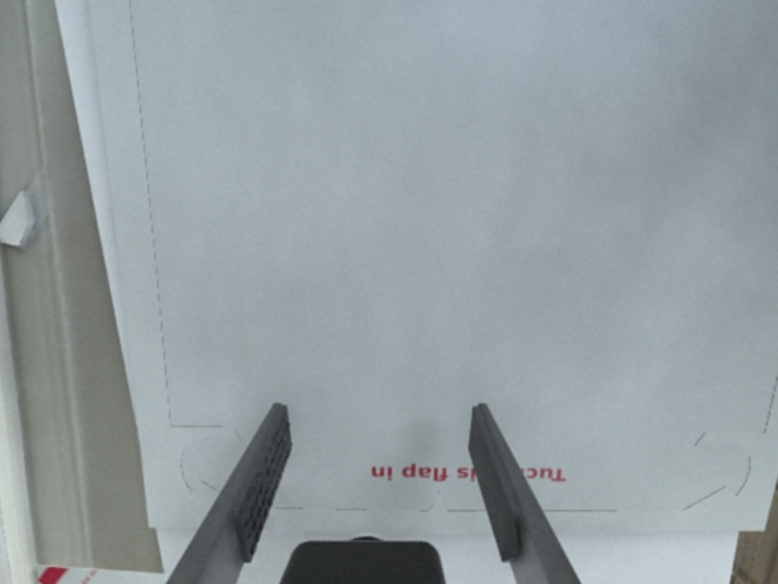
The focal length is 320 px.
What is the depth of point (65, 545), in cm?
23.7
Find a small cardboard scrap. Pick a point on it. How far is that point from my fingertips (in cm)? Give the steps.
Where the fingertips would meet: at (379, 427), depth: about 14.8 cm
Small cardboard scrap: at (20, 211), depth: about 19.1 cm
Forward = object depth - fingertip depth = 19.1 - 14.8 = 4.3 cm
Right of the fingertips: about -21.3 cm
Down from the fingertips: about -11.0 cm
Distance = sqrt(forward^2 + right^2 + down^2) = sqrt(4.3^2 + (-21.3)^2 + (-11.0)^2) = 24.4 cm
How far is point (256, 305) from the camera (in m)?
0.182
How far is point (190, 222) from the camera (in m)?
0.174
